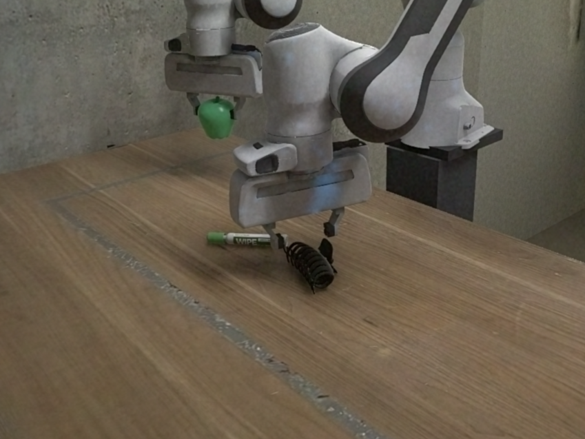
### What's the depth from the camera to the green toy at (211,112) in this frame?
3.9 feet

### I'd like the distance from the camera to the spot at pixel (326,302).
2.8 feet

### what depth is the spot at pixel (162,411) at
2.2 feet

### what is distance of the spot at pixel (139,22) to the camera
4.7 feet

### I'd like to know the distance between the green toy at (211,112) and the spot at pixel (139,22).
1.3 feet

